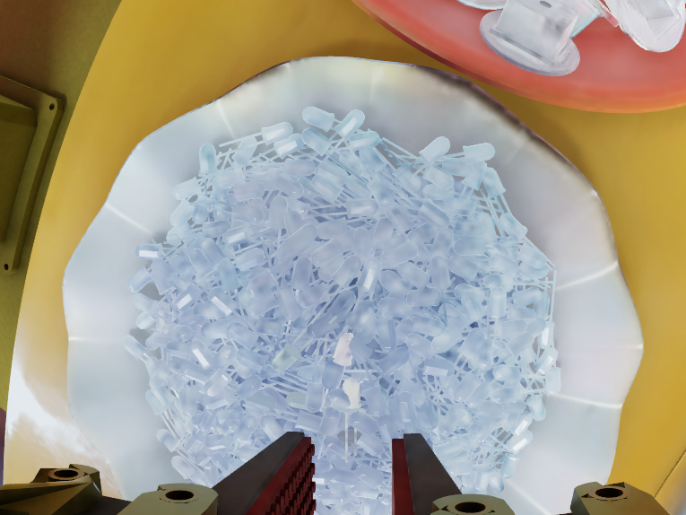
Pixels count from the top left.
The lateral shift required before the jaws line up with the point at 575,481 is 3 in right.
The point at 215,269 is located 3 in from the end effector's fingertips.
